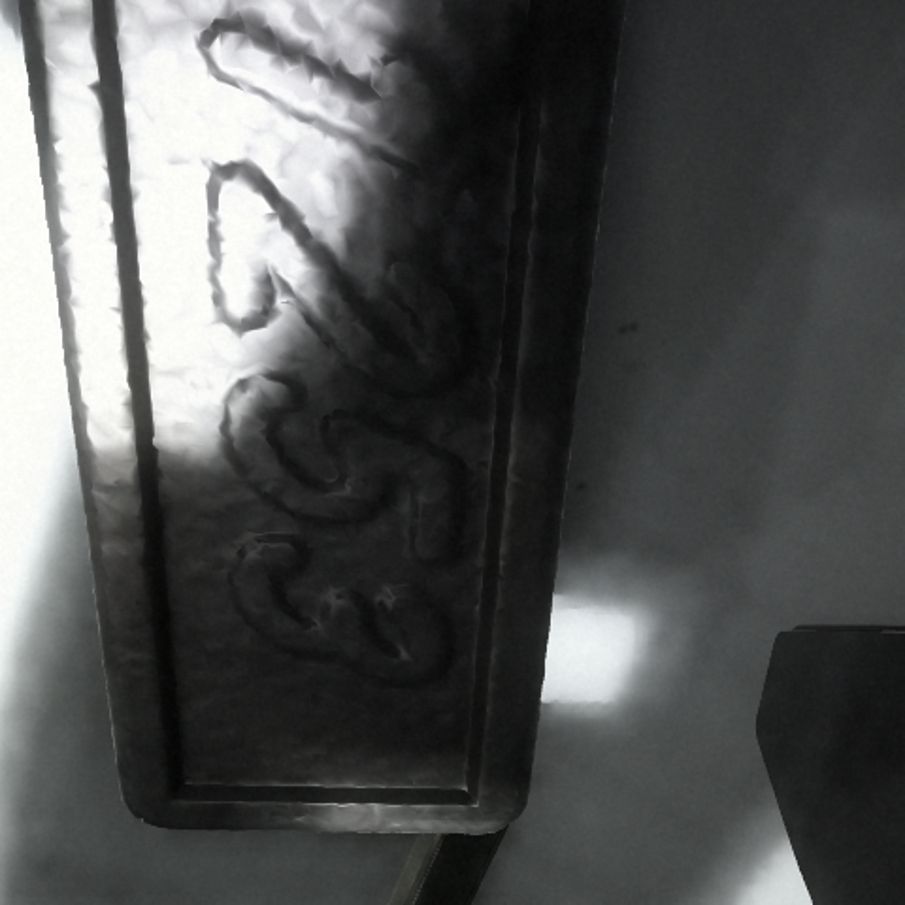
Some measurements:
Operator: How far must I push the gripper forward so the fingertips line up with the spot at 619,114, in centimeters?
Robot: 5.7 centimeters ahead.
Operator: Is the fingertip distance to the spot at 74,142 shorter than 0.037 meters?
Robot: nope
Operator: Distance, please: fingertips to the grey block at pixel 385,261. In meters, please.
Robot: It measures 0.038 meters.
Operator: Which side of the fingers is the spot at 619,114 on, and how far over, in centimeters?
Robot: About 3.1 centimeters right.
